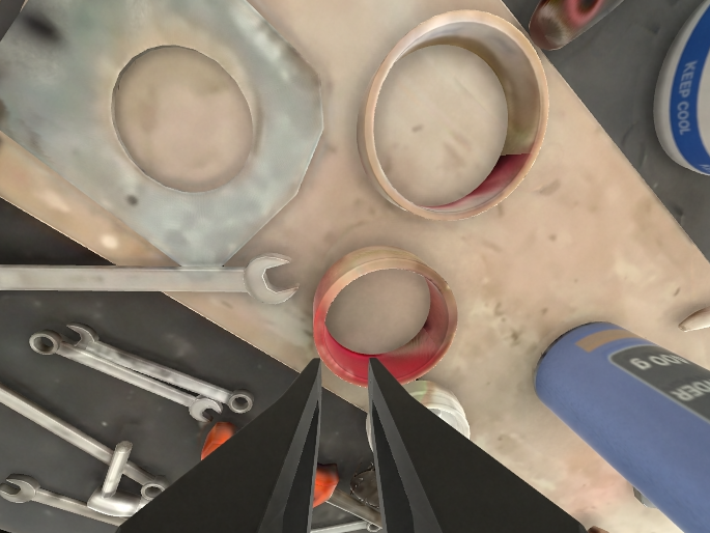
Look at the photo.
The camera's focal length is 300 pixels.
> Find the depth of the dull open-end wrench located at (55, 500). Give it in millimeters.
203 millimeters.
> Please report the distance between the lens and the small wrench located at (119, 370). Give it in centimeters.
17.4 centimeters.
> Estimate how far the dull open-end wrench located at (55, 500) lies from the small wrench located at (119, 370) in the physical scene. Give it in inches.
~5.1 inches
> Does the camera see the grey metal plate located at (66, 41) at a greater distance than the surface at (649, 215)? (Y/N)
N
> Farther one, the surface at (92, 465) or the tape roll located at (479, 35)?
The surface at (92, 465) is further.
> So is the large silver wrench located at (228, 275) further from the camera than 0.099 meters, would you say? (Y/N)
Y
